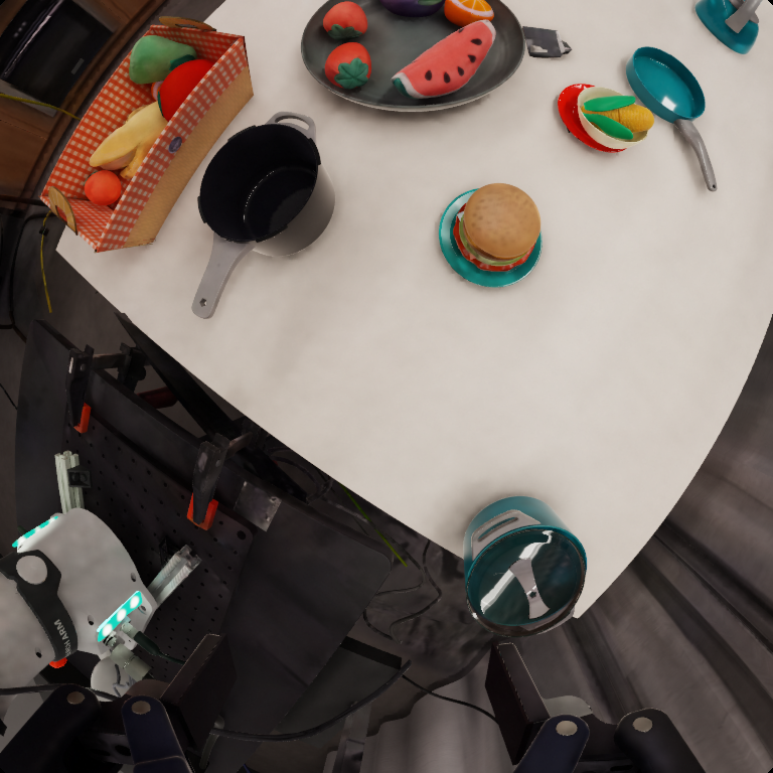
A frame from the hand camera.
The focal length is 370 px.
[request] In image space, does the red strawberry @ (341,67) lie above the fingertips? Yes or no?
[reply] Yes
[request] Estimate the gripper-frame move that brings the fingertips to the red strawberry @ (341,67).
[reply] Left by 3.6 centimeters, up by 41.5 centimeters, forward by 16.2 centimeters
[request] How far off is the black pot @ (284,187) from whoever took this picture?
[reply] ~34.5 centimeters
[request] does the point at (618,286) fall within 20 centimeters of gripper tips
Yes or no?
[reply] No
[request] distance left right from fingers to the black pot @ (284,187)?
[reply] Left by 9.8 centimeters
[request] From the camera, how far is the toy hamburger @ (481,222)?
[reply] ~27.1 centimeters
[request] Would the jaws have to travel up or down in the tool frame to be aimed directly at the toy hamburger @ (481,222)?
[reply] Up
